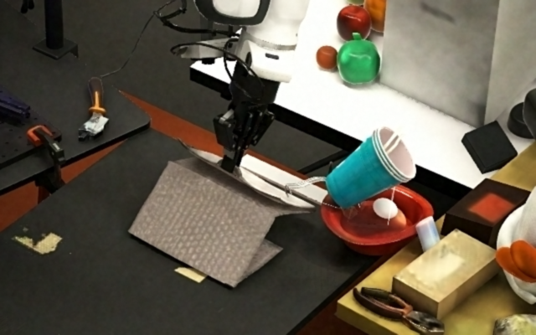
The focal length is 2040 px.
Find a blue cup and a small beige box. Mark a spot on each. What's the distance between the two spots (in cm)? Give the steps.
Blue cup: pixel (394, 163), depth ≈ 321.0 cm
Small beige box: pixel (436, 285), depth ≈ 304.7 cm
Difference across the image ≈ 18.9 cm
Depth difference = 321.0 - 304.7 = 16.3 cm
Distance = √(difference across the image² + depth difference²) = √(18.9² + 16.3²) = 25.0 cm
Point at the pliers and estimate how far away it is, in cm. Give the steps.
Pixel: (414, 322)
Edges: (352, 289), (444, 330)
Apparent size = √((444 - 352)² + (330 - 289)²) = 101 px
True size ≈ 15.9 cm
Depth = focal length × true size / apparent size = 2040 × 15.9 / 101 = 321.1 cm
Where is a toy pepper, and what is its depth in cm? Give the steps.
Pixel: (351, 63)
Edges: (345, 81), (371, 42)
Apparent size = √((371 - 345)² + (81 - 42)²) = 47 px
True size ≈ 8.5 cm
Depth = focal length × true size / apparent size = 2040 × 8.5 / 47 = 368.9 cm
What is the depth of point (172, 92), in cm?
483.2
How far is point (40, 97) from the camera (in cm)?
349.9
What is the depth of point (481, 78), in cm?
355.9
